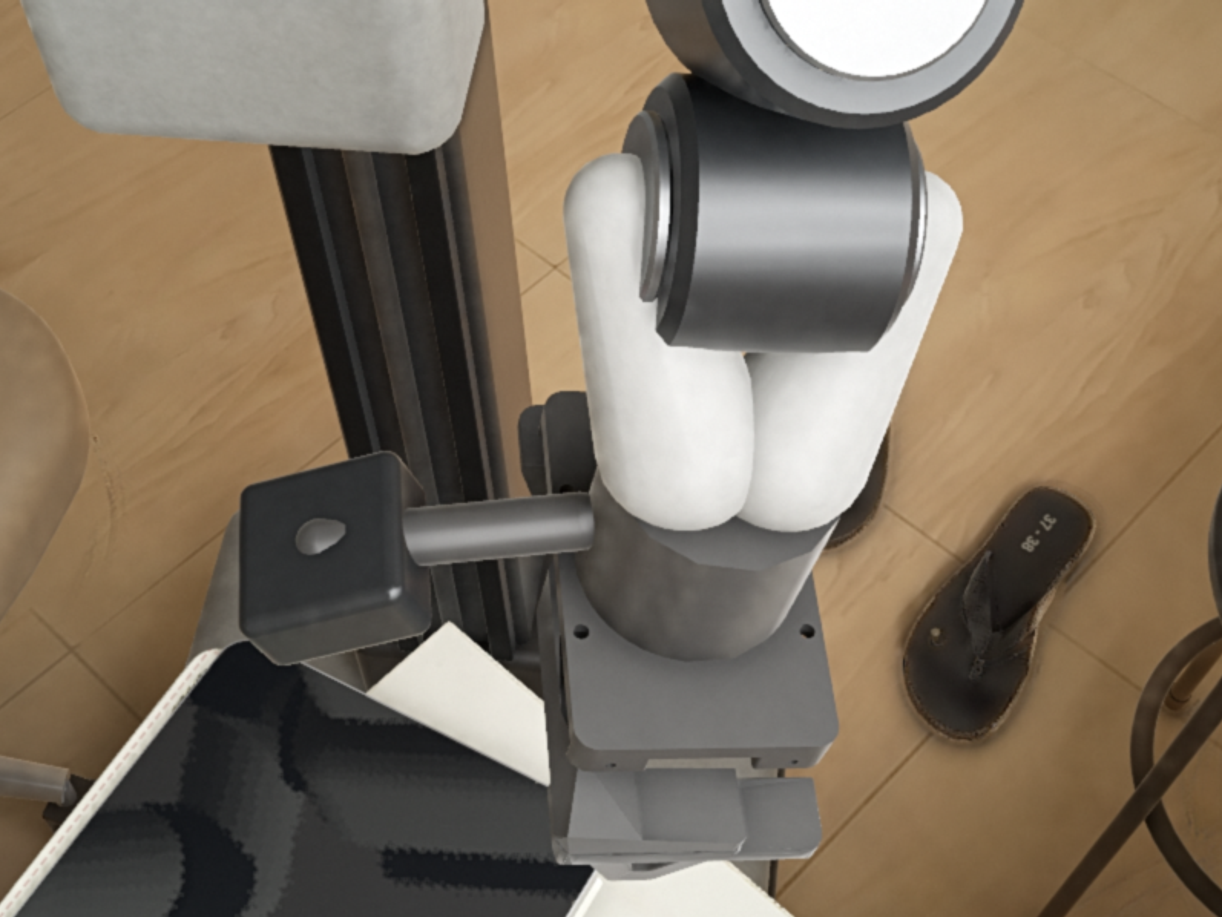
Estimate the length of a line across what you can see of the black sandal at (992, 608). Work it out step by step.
True size ≈ 9.1 cm
Opposite edges: (944, 585), (1037, 629)
Size in the image = √((1037 − 944)² + (629 − 585)²) = 103 px
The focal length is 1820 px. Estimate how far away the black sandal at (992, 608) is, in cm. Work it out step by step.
Depth = focal length × true size ÷ size in the image = 1820 × 9.1 ÷ 103 = 160.8 cm
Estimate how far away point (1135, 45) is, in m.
2.06
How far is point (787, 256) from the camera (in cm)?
36.2
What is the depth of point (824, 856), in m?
1.51
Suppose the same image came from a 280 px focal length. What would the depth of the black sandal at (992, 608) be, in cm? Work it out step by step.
Depth = focal length × true size ÷ size in the image = 280 × 9.1 ÷ 103 = 24.7 cm
